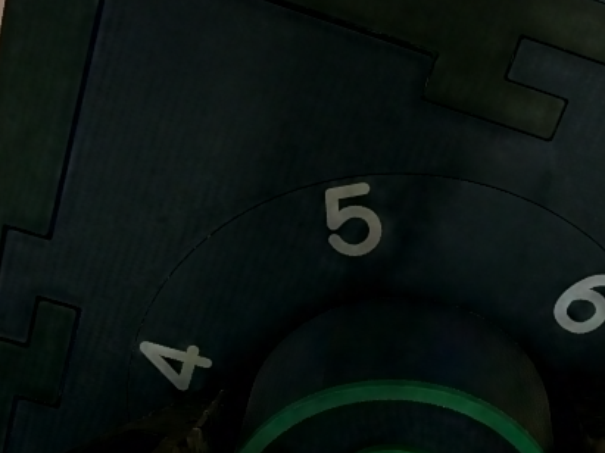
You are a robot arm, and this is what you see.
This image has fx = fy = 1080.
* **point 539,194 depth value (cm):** 13
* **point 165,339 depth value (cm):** 14
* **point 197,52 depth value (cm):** 13
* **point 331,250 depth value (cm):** 14
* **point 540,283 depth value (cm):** 14
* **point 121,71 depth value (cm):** 13
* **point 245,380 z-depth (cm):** 15
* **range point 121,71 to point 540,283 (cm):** 6
